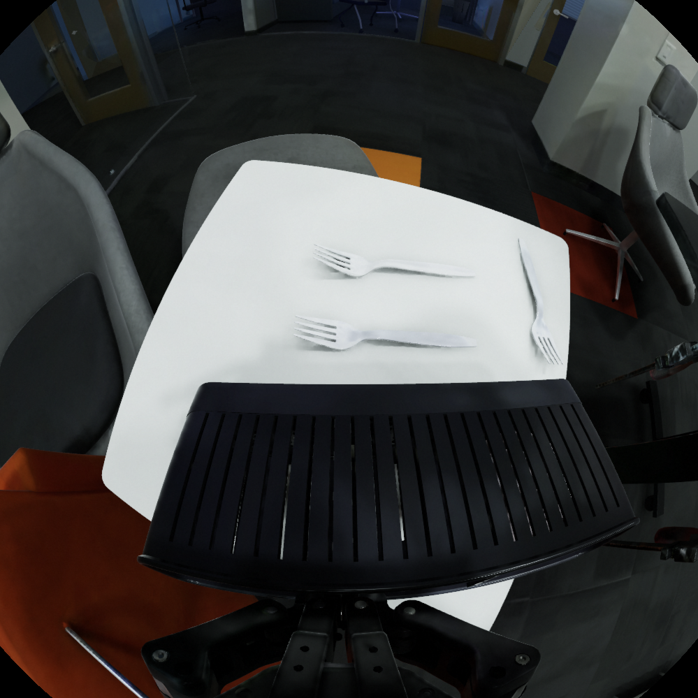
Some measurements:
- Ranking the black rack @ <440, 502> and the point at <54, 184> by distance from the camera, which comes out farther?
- The point at <54, 184>
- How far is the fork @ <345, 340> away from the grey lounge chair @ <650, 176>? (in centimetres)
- Approximately 125.0 centimetres
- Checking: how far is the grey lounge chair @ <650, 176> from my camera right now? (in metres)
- Approximately 0.602 metres
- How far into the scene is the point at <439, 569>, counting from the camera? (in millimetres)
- Approximately 99 millimetres
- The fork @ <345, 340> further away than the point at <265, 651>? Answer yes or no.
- Yes
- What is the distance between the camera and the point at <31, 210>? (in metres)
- Approximately 0.412 metres
